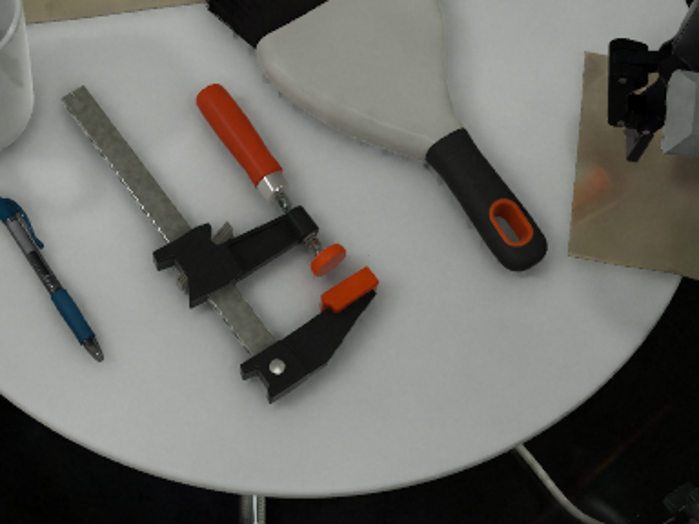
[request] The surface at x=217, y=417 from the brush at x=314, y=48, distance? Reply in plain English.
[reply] The segment joining the surface at x=217, y=417 and the brush at x=314, y=48 has a length of 26.5 centimeters.
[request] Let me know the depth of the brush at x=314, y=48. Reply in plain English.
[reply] The camera's distance to the brush at x=314, y=48 comes out to 88.5 centimeters.
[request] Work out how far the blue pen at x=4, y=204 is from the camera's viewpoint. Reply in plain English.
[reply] Seen from the camera, the blue pen at x=4, y=204 lies at a depth of 83.1 centimeters.
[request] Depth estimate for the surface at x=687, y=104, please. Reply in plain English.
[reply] In this image, the depth of the surface at x=687, y=104 is roughly 66.4 centimeters.
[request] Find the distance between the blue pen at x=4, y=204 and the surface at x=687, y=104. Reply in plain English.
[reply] The estimated distance from the surface at x=687, y=104 to the blue pen at x=4, y=204 is 43.5 centimeters.
